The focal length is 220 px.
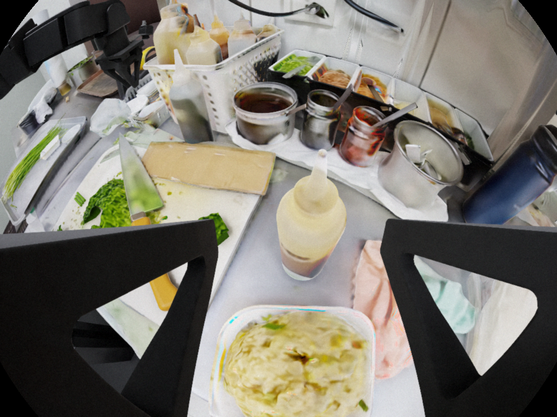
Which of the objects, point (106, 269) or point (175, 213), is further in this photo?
point (175, 213)

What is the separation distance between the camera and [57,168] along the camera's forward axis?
1.152 ft

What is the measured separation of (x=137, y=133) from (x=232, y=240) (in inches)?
13.54

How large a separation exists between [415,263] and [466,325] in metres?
0.129

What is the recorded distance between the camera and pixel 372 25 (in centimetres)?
28.7

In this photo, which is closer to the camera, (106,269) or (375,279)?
(106,269)

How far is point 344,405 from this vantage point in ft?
0.438

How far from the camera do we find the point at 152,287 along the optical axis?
0.208 m

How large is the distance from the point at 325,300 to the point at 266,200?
6.11 inches

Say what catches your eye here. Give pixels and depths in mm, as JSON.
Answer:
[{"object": "large knife", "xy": [136, 182], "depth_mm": 288}, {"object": "metal spoon handle", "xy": [404, 109], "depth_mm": 254}, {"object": "chunky yellowish food", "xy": [292, 376], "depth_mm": 145}, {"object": "blue thermos flask", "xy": [497, 202], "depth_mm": 215}, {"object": "squeeze bottle", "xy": [298, 218], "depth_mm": 138}, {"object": "flat brown cardboard", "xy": [167, 157], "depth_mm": 323}]

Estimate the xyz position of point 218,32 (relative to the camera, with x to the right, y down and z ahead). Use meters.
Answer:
(-0.128, -0.375, 0.350)

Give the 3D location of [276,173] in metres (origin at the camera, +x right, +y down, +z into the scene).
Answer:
(-0.003, -0.054, 0.332)

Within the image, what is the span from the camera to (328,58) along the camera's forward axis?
38.2 centimetres

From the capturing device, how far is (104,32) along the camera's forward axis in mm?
218

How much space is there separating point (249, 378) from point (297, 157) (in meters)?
0.302

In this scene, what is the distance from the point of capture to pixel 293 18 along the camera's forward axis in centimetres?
33.5

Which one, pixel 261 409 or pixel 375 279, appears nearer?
pixel 261 409

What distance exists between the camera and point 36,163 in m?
0.372
